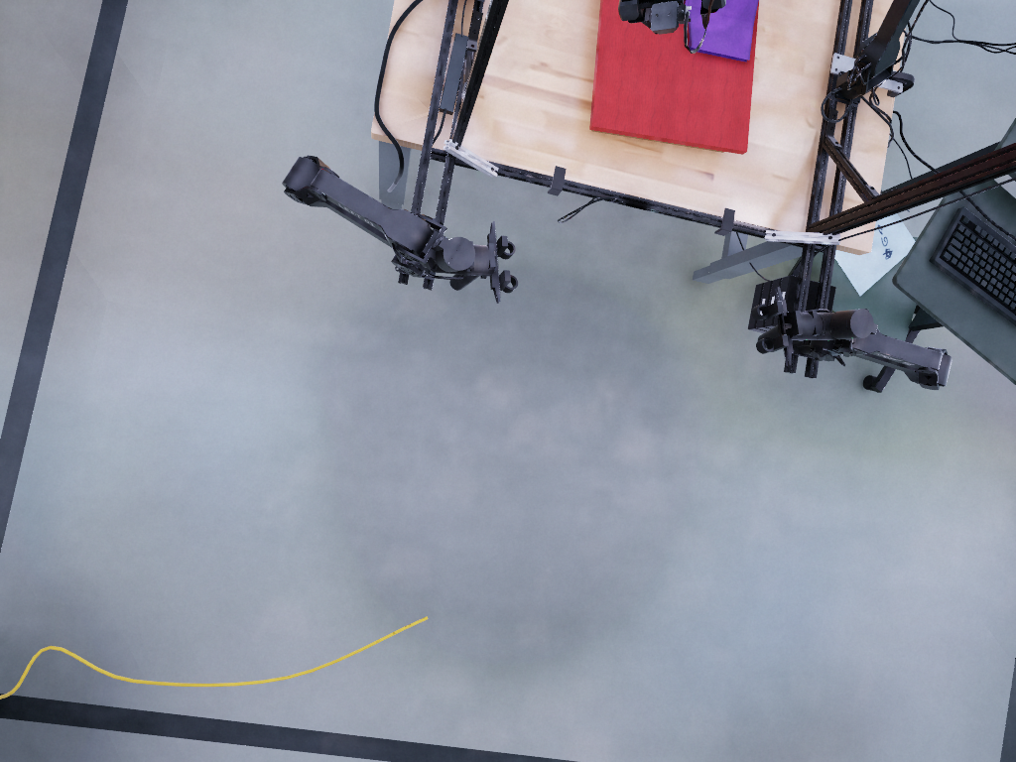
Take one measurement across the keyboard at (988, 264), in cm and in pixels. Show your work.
True span ≈ 15.8 cm
Edges: (968, 291), (1007, 240)
Span in the image = √((1007 - 968)² + (291 - 240)²) = 64 px
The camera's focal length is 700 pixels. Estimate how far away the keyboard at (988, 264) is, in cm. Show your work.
Distance from the camera = focal length × true span / span in the image = 700 × 15.8 / 64 = 172.8 cm
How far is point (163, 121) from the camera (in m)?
2.18
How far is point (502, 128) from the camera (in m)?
1.53
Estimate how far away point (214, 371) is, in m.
2.20
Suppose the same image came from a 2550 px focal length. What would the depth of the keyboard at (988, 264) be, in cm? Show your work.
Distance from the camera = focal length × true span / span in the image = 2550 × 15.8 / 64 = 629.5 cm
